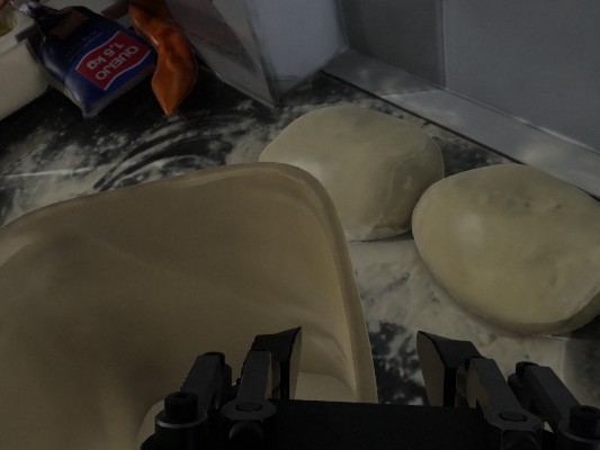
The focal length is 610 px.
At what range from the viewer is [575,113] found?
570 millimetres

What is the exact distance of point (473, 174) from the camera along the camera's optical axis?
20.98 inches

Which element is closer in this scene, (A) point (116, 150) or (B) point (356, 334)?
(B) point (356, 334)

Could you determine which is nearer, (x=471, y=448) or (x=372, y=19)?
(x=471, y=448)

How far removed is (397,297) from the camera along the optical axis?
525 mm

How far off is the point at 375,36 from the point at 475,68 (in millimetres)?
145

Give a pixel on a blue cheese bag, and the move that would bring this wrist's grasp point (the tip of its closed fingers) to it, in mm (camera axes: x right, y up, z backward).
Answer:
[101, 44], offset (-287, 284, -586)

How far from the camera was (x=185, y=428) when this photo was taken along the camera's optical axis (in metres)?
0.114

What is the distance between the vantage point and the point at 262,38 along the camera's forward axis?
681 mm

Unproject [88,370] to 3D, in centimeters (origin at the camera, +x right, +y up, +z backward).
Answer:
(-11.3, -7.8, -32.8)

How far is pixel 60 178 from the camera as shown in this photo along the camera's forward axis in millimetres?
737

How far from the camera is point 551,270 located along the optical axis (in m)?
0.449

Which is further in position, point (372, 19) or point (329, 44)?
point (329, 44)

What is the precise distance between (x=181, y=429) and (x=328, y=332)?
22.5 cm

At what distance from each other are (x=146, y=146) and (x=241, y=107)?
0.124m

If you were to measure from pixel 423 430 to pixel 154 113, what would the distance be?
2.340 ft

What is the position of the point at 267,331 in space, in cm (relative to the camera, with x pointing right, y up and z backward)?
(-1.9, -6.2, -35.2)

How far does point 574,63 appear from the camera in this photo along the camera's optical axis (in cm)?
53.6
